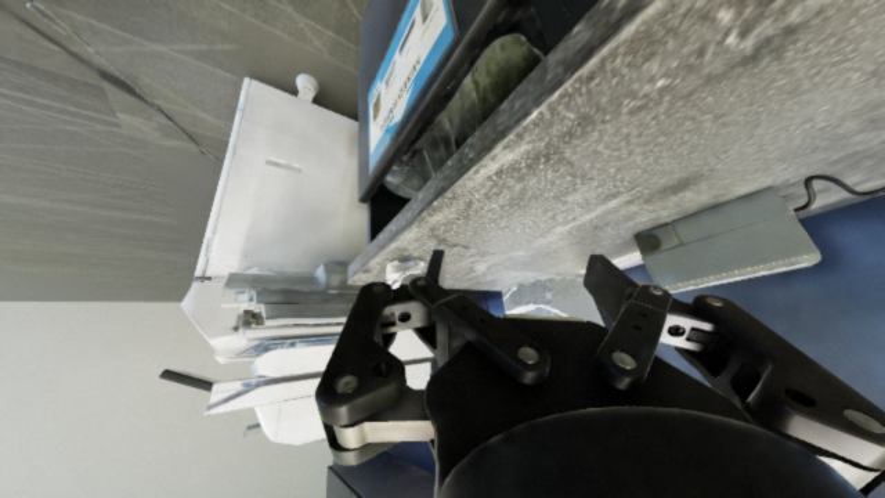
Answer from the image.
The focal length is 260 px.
Input: my fingertips and pixel (x=692, y=17), less than 350 mm apart? Yes or no?
Output: yes
Input: Work out how much the end effector should move sideways and vertically to point at pixel (x=817, y=174).
Output: right by 393 mm / up by 27 mm
Input: How far to go forward till I'm level with pixel (x=817, y=174)?
Output: 198 mm
Input: Determine the left-right offset of pixel (x=664, y=53) from the fingertips.
Output: right by 82 mm
Input: From the tips of the fingers, how far forward along the approach axis is pixel (x=664, y=53)?
Output: 38 mm
Input: From the camera's perspective on the wrist, up or down to point at pixel (x=664, y=53)?
Output: up
